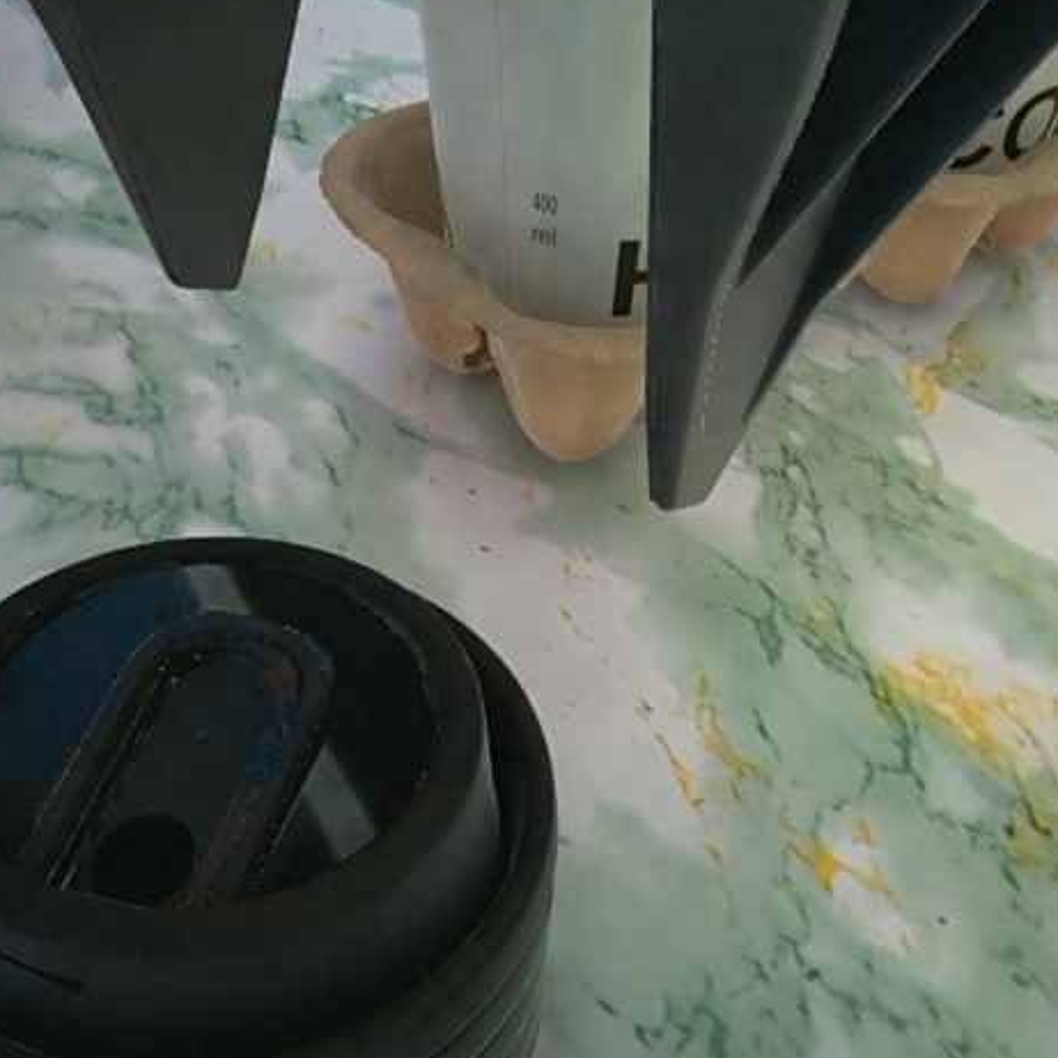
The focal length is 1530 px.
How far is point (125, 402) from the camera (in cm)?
33.5
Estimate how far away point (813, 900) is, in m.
0.256
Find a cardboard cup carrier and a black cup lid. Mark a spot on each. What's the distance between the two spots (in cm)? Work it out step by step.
Cardboard cup carrier: pixel (389, 180), depth ≈ 33.5 cm
Black cup lid: pixel (310, 820), depth ≈ 18.4 cm
Offset in the image plane ≈ 12.2 cm
Depth offset = 33.5 − 18.4 = 15.1 cm
Distance = √(offset in the image plane² + depth offset²) = √(12.2² + 15.1²) = 19.4 cm
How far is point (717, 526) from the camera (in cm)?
32.1
